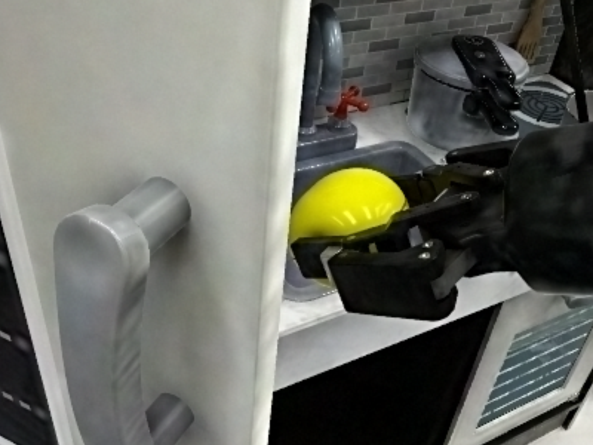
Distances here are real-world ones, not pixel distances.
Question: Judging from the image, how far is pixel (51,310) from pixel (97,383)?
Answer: It's about 6.4 centimetres.

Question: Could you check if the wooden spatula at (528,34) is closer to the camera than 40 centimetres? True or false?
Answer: false

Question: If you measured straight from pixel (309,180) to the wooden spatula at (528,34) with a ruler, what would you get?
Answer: Close to 38.7 centimetres.

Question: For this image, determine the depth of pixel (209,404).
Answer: That's 19.3 centimetres.

